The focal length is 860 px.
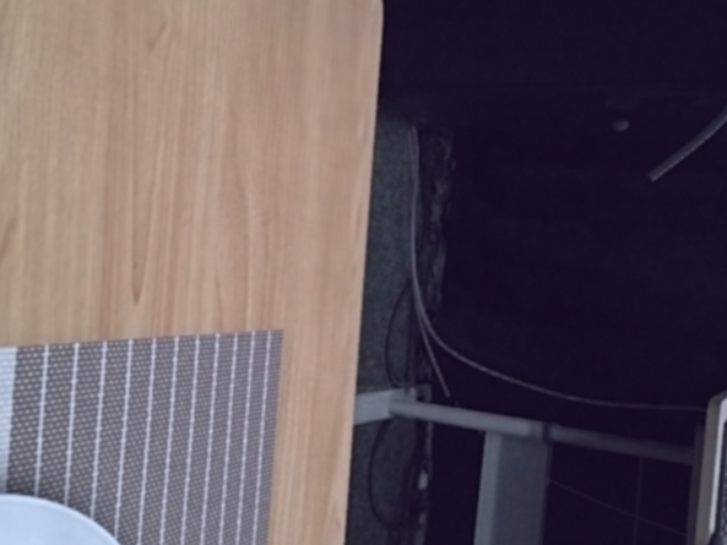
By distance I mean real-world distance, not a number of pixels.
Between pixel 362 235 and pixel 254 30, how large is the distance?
13.9 cm

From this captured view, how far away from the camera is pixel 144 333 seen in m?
0.318

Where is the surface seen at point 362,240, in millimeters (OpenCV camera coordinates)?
(-1, -17, 466)

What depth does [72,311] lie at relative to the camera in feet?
0.940

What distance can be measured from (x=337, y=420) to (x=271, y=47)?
0.649ft

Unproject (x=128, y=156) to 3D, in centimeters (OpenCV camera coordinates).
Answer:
(-8.4, -4.2, 30.4)

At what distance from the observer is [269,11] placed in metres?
0.374

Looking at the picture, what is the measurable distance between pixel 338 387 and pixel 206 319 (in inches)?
4.87

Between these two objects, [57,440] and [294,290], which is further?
[294,290]

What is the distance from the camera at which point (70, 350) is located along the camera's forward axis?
11.18 inches

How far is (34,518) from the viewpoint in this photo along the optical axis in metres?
0.257

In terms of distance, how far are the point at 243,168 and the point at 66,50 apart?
0.104 m

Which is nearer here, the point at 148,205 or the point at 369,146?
the point at 148,205

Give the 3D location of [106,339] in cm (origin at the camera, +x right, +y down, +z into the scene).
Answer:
(-9.1, 2.4, 30.1)

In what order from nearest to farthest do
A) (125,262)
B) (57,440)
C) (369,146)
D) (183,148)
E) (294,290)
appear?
(57,440)
(125,262)
(183,148)
(294,290)
(369,146)

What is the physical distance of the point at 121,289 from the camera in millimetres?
306

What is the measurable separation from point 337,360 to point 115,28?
218mm

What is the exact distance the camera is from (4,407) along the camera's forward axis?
0.262m

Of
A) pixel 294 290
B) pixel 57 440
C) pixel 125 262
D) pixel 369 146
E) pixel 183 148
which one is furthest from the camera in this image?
pixel 369 146

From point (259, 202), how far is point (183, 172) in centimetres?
5.3

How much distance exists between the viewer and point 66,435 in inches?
11.23

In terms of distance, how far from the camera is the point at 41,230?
0.893 feet
